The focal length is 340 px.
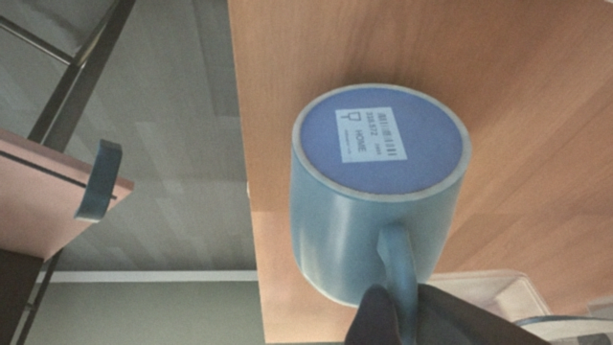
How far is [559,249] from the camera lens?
0.389 metres

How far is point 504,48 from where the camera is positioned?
16.6 centimetres

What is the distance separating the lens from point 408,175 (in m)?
0.129

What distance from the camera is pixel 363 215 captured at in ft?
0.411

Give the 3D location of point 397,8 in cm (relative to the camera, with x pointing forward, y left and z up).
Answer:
(14.7, -4.0, 7.2)

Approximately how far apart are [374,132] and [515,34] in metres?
0.087

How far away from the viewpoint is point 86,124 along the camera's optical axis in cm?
146.6

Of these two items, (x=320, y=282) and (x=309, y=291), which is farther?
(x=309, y=291)

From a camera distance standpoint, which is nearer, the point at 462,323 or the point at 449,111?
the point at 462,323

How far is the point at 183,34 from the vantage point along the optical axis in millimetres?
1138

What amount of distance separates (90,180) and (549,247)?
57.7 cm

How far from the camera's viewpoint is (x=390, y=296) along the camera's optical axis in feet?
0.399

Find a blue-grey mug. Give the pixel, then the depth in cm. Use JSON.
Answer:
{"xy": [411, 172], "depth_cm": 13.0}

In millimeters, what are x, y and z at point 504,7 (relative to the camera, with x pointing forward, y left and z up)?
(148, -87, 73)

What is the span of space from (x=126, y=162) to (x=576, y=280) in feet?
5.862

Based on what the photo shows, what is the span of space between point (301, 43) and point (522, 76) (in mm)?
121

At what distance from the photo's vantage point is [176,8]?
1062 millimetres

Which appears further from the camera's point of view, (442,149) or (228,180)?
(228,180)
